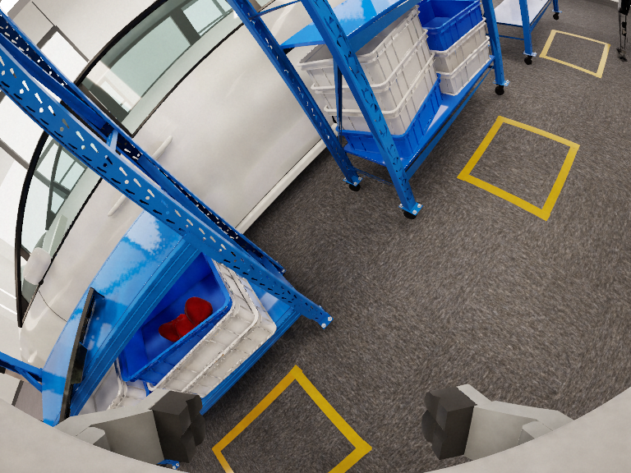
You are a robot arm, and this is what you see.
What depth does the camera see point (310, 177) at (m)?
About 1.86 m

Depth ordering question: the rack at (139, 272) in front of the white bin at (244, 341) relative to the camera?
Yes

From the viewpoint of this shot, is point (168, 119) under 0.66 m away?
No

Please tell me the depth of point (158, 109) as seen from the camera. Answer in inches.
About 49 in

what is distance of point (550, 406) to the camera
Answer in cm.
About 67 cm

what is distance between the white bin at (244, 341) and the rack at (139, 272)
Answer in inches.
About 18 in

